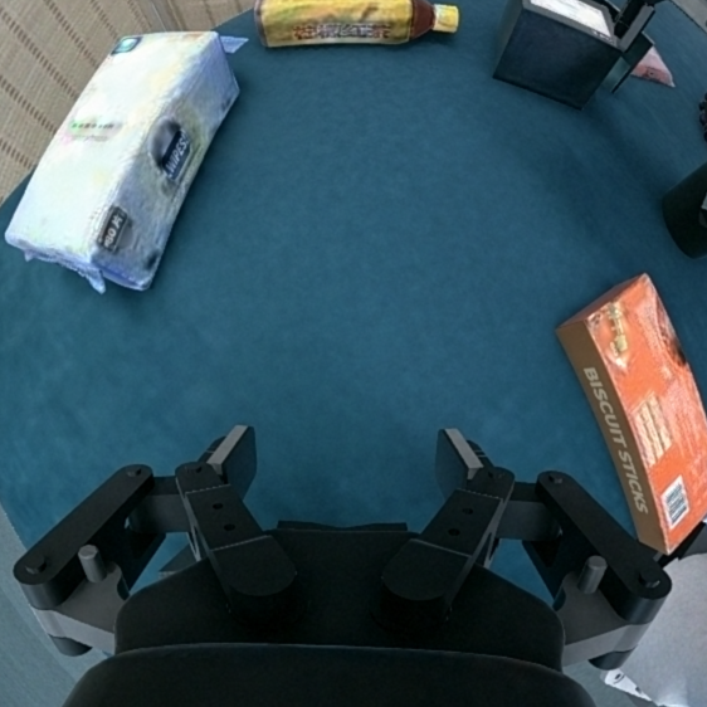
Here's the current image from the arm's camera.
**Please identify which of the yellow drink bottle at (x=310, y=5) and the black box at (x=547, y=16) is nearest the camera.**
black box

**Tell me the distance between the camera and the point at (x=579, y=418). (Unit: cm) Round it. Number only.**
27

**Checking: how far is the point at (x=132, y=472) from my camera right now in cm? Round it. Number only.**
9

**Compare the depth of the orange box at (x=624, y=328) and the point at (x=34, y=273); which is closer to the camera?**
orange box at (x=624, y=328)

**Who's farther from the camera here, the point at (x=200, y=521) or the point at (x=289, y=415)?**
point at (x=289, y=415)

